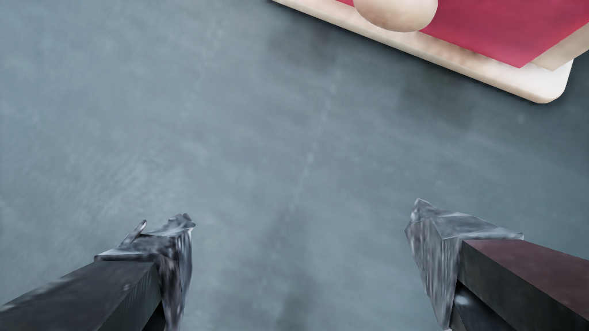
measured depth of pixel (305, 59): 22.4 centimetres.
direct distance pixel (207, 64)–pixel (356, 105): 5.6 centimetres.
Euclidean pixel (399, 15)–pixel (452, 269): 7.5 centimetres.
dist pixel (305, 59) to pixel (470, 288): 12.7 centimetres.
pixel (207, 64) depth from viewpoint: 22.0 centimetres.
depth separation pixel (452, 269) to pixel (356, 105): 9.9 centimetres.
